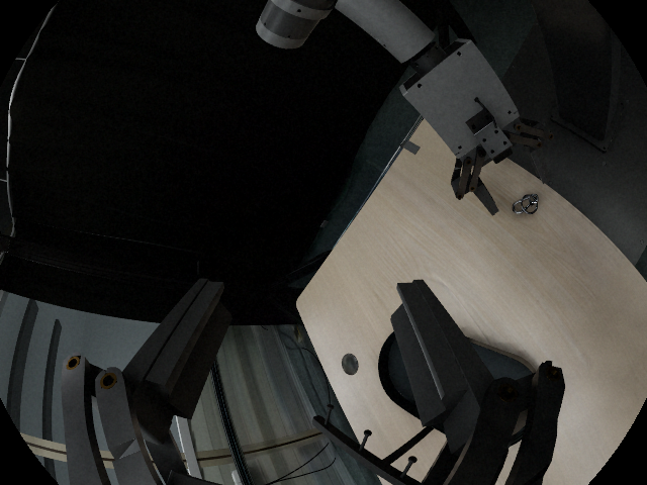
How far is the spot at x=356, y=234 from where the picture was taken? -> Roughly 56.1 centimeters.
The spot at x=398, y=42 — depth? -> Roughly 15.8 centimeters from the viewpoint.
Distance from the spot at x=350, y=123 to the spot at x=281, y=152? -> My estimate is 49.3 centimeters.
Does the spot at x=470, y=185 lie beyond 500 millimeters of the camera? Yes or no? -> No
